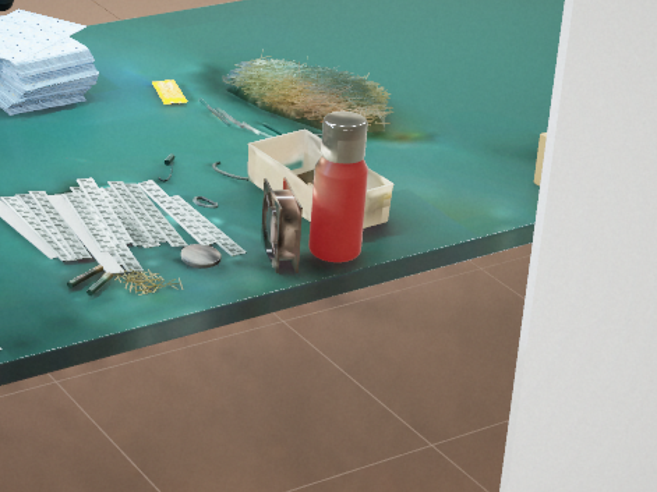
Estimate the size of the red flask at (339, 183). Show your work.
Physical span ≈ 25.5 cm
Edge pixels: (334, 261), (345, 111)
Span in the image = √((345 - 334)² + (261 - 111)²) = 150 px
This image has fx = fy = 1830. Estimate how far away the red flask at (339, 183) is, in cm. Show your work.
Distance = focal length × physical span / span in the image = 1830 × 25.5 / 150 = 311.1 cm
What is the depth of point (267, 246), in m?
3.11
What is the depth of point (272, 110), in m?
3.64
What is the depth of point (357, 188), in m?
3.03
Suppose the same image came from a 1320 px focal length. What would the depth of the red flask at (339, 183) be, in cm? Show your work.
Distance = focal length × physical span / span in the image = 1320 × 25.5 / 150 = 224.4 cm
